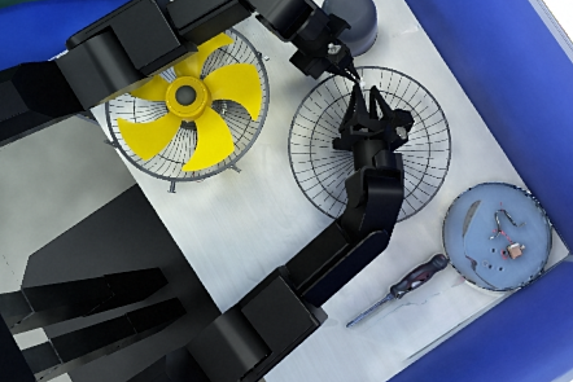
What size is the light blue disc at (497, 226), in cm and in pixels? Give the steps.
Actual size ≈ 20.0 cm
Edge pixels: (497, 181), (497, 291)
Size in pixels = 291 − 181 = 110 px
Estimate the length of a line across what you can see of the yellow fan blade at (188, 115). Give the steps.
Actual size ≈ 25.4 cm
Edge pixels: (134, 152), (257, 71)
Size in pixels = √((257 − 134)² + (152 − 71)²) = 147 px
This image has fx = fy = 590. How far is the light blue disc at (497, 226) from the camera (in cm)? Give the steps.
Depth = focal length × actual size ÷ size in pixels = 590 × 20.0 ÷ 110 = 107.3 cm
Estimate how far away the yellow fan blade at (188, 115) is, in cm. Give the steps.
Depth = focal length × actual size ÷ size in pixels = 590 × 25.4 ÷ 147 = 101.9 cm
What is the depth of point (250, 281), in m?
1.100
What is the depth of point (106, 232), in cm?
162.4
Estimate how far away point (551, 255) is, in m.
1.087
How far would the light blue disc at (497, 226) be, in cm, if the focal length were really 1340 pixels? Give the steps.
Depth = focal length × actual size ÷ size in pixels = 1340 × 20.0 ÷ 110 = 243.6 cm
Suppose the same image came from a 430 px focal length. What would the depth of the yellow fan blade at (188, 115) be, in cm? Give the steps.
Depth = focal length × actual size ÷ size in pixels = 430 × 25.4 ÷ 147 = 74.3 cm
